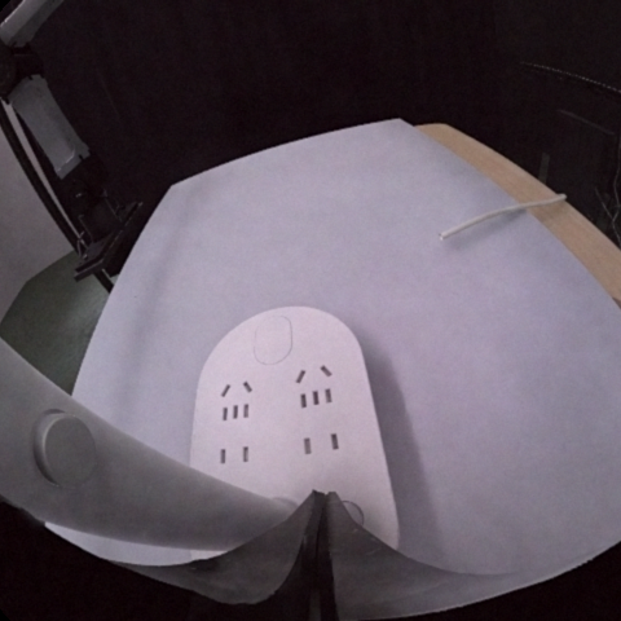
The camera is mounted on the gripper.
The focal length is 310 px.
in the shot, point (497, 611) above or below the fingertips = below
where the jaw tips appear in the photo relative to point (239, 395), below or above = below
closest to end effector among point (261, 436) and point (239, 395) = point (261, 436)
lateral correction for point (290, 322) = left
